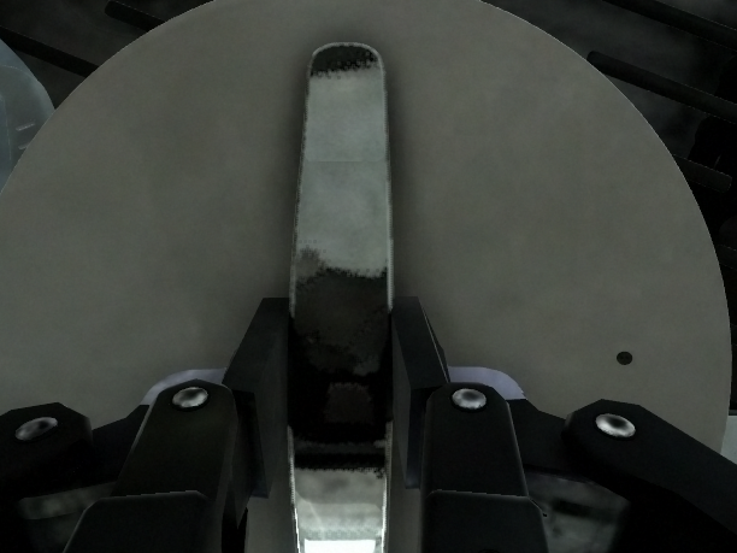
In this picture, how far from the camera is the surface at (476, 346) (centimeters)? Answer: 13.5 cm
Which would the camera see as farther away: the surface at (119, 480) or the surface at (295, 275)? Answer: the surface at (295, 275)
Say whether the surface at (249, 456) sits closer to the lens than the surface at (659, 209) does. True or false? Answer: true
